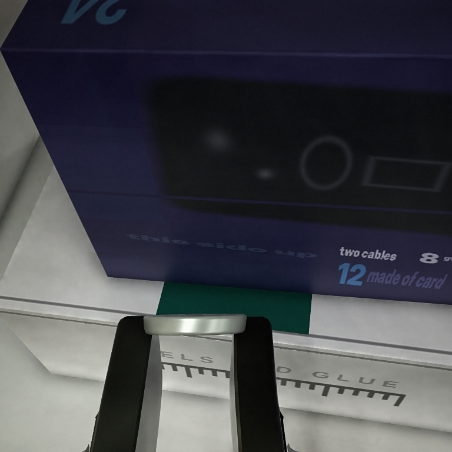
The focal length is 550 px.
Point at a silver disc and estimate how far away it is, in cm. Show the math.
Position in the image: (212, 326)
Endpoints: (143, 324), (246, 324)
Size in pixels = 246 - 143 = 103 px
Real size ≈ 1.8 cm
Distance = focal length * real size / size in pixels = 550 * 1.8 / 103 = 9.6 cm
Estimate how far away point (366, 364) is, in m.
0.19
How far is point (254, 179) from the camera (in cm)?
15.5
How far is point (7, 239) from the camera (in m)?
0.32
